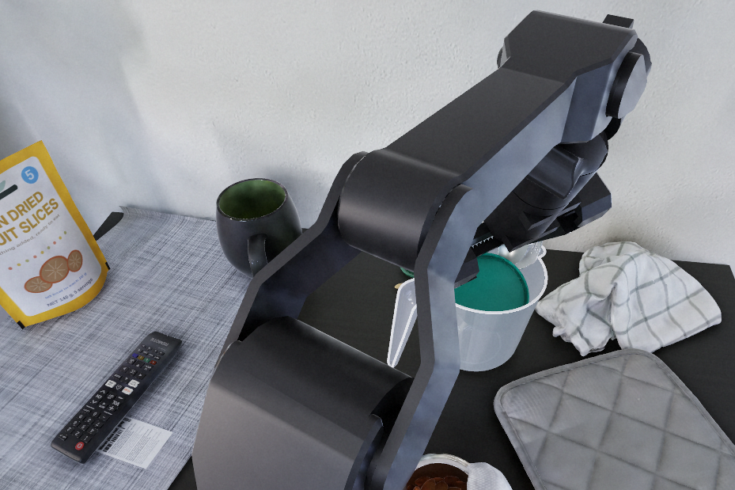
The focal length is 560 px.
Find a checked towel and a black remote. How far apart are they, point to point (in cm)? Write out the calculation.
Checked towel: pixel (634, 296), depth: about 66.1 cm
Black remote: pixel (146, 366), depth: about 62.0 cm
Offset across the image: about 56.7 cm
Depth offset = 66.1 - 62.0 = 4.1 cm
Distance = sqrt(offset across the image^2 + depth offset^2) = sqrt(56.7^2 + 4.1^2) = 56.8 cm
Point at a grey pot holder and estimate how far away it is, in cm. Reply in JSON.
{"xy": [568, 431], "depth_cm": 56.5}
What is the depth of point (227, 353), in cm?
20.7
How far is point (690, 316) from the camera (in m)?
0.676
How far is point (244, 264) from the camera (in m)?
0.695
